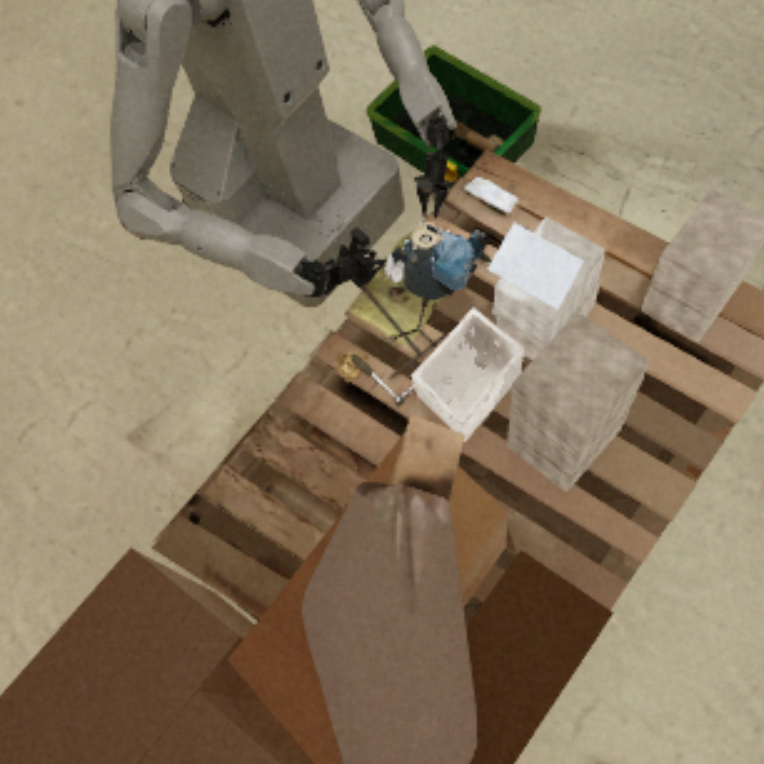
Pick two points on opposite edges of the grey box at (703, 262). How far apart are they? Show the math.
Actual size ≈ 20.3 cm
Edges: (669, 243), (740, 284)
Size in the image = √((740 - 669)² + (284 - 243)²) = 82 px
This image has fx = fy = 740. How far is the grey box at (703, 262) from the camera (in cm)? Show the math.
Distance = focal length · actual size / size in the image = 740 · 20.3 / 82 = 183.2 cm
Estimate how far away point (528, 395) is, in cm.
152.8
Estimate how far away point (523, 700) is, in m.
1.41
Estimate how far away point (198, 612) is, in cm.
152.9
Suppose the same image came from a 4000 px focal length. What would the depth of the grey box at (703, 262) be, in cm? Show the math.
Distance = focal length · actual size / size in the image = 4000 · 20.3 / 82 = 990.2 cm
